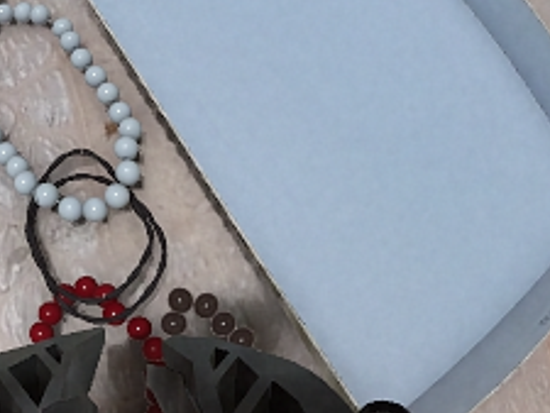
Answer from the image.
Q1. closer to camera: the white bead bracelet seen at x=125, y=169 or the spot at pixel x=509, y=74?
A1. the white bead bracelet seen at x=125, y=169

Q2. From the camera's point of view, which is nearer: the spot at pixel x=477, y=52 or the black hair tie seen at x=55, y=289?
A2. the black hair tie seen at x=55, y=289

Q3. What's the camera-distance offset of the spot at pixel x=355, y=301 beyond the dark brown bead bracelet seen at x=177, y=296 in inches?
A3. 1.1 in

